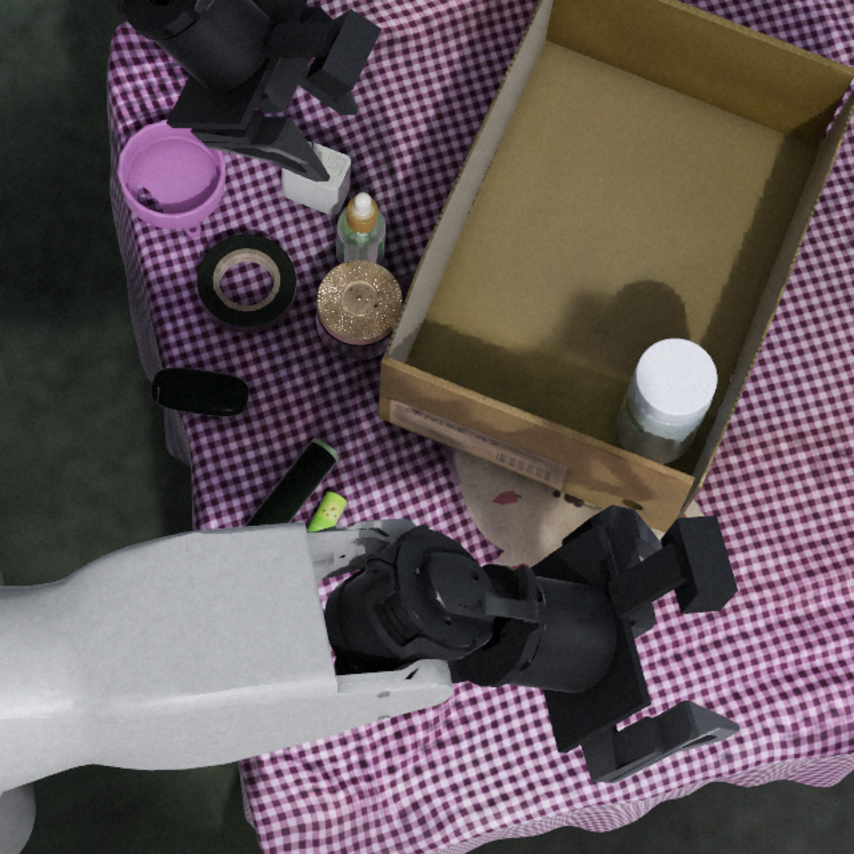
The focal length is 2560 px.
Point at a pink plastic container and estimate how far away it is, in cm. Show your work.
Position in the image: (176, 163)
Edges: (121, 151), (219, 201)
Size in the image = √((219 − 121)² + (201 − 151)²) = 110 px
True size ≈ 7.1 cm
Depth = focal length × true size ÷ size in the image = 2560 × 7.1 ÷ 110 = 165.2 cm
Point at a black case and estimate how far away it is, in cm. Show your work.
Position in the image: (178, 384)
Edges: (152, 385), (247, 398)
Size in the image = √((247 − 152)² + (398 − 385)²) = 96 px
True size ≈ 6.1 cm
Depth = focal length × true size ÷ size in the image = 2560 × 6.1 ÷ 96 = 162.7 cm
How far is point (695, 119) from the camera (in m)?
1.702
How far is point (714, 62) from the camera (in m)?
1.652
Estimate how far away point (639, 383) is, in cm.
153.5
